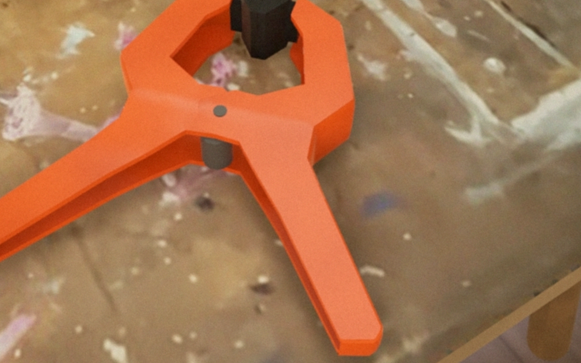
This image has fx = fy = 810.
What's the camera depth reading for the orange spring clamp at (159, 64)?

Its depth is about 301 mm.

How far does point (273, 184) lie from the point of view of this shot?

Its depth is about 277 mm.

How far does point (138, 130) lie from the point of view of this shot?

Around 287 mm.

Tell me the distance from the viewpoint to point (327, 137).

About 298 mm from the camera.

